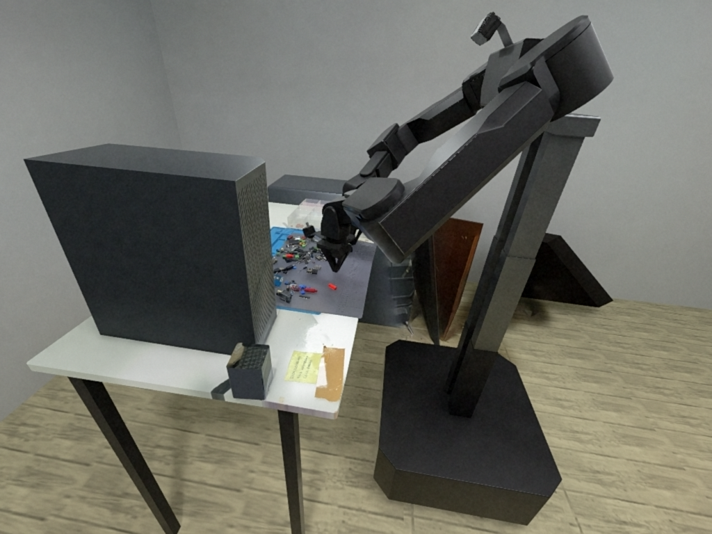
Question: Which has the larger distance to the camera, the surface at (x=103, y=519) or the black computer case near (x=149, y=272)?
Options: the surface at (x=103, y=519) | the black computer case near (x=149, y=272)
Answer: the surface at (x=103, y=519)

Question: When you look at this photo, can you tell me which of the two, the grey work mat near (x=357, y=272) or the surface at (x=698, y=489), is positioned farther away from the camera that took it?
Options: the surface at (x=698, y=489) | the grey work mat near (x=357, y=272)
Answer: the surface at (x=698, y=489)

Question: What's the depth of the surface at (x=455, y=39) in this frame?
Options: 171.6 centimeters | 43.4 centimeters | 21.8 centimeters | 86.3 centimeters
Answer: 171.6 centimeters

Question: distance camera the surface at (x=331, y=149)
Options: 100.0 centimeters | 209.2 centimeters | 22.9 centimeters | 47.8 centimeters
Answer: 209.2 centimeters

